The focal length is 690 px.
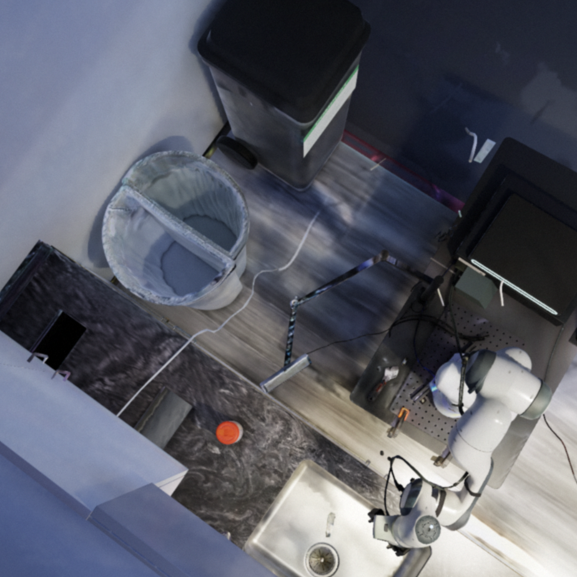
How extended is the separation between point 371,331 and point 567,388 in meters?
0.922

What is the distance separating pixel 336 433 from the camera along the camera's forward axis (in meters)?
3.158

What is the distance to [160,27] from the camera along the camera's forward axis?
7.494 feet

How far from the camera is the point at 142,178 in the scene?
8.958 ft

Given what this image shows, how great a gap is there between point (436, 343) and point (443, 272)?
0.261 m

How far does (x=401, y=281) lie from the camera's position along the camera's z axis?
129.15 inches

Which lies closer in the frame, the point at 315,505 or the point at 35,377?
the point at 35,377

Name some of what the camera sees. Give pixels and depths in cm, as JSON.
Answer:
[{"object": "wheeled bin", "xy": [311, 67], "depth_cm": 237.7}]

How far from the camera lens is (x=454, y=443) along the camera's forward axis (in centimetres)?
171.3

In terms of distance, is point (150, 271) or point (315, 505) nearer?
point (315, 505)

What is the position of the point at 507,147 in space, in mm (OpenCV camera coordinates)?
(810, -523, 2605)

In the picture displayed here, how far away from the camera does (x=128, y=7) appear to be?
205.6 cm

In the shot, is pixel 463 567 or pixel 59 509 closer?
pixel 59 509

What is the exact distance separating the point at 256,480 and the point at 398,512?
484mm

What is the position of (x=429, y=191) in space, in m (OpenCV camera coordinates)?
(0.678, -0.464, 3.352)

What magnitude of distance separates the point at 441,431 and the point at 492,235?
70.0 cm

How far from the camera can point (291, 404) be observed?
10.455 ft

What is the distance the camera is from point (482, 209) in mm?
2563
